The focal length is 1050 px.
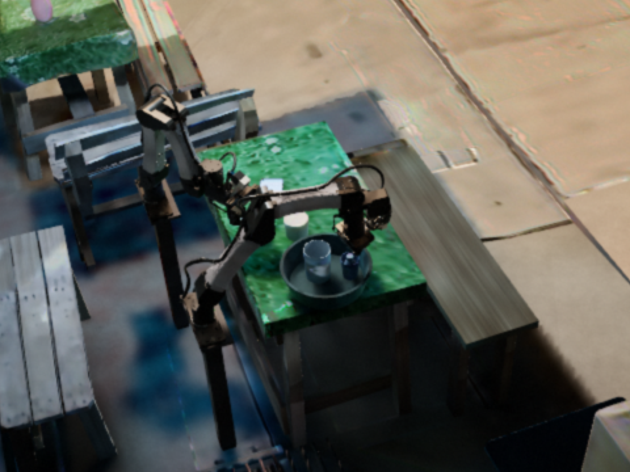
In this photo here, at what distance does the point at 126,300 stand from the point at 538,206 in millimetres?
1663

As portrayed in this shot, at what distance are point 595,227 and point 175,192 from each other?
1.611m

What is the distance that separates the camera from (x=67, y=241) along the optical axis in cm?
406.3

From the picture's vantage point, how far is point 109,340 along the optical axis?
3.684 metres

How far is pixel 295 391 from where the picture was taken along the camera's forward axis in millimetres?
3172

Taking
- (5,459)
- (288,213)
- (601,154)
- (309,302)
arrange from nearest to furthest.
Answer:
(288,213) → (309,302) → (5,459) → (601,154)

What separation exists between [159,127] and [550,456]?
55.46 inches

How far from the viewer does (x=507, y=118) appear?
4518mm

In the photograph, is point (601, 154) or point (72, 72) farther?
point (601, 154)

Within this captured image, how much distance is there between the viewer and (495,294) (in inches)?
125.72

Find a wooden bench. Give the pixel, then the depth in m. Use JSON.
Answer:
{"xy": [97, 142], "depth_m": 3.468}

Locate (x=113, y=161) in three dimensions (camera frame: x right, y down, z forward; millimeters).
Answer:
(-702, -258, 3635)

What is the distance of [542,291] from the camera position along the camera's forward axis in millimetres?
3839

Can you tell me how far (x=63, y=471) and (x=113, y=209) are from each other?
3.566 feet

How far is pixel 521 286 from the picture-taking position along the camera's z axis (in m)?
3.860

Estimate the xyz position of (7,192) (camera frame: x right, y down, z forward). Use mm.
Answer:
(-1268, -181, 4288)

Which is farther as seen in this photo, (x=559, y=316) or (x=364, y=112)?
(x=364, y=112)

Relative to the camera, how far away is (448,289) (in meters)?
3.217
